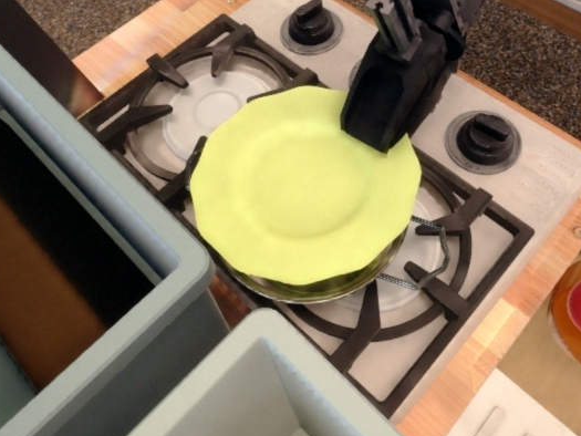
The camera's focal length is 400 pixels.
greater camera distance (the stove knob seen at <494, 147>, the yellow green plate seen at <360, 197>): stove knob
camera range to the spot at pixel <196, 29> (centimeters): 34.9
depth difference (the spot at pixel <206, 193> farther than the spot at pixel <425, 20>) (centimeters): 2.9
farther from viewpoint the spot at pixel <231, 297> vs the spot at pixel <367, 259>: spot at pixel <231, 297>
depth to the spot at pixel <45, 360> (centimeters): 10.3
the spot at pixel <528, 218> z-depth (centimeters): 22.3
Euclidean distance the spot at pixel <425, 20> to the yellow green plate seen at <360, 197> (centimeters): 7.6
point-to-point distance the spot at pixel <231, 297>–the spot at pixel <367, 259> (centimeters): 11.6
